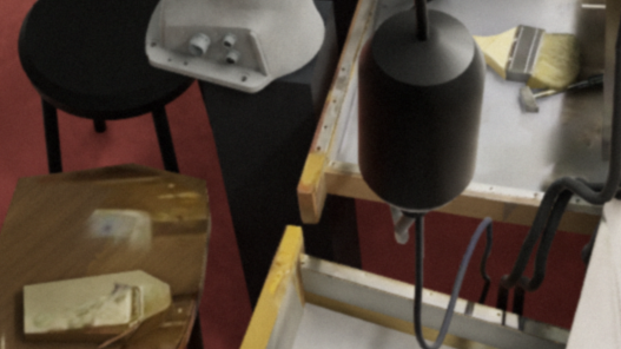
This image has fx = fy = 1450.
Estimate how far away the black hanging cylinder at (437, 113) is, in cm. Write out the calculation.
Actual span ≈ 8.4 cm
Endpoints: (358, 113), (481, 113)
Apparent span = 481 - 358 = 123 px
Distance from the camera = focal length * actual span / apparent span = 1450 * 8.4 / 123 = 99.0 cm
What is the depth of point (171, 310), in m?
1.890
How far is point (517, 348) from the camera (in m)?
1.553
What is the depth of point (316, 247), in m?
2.026
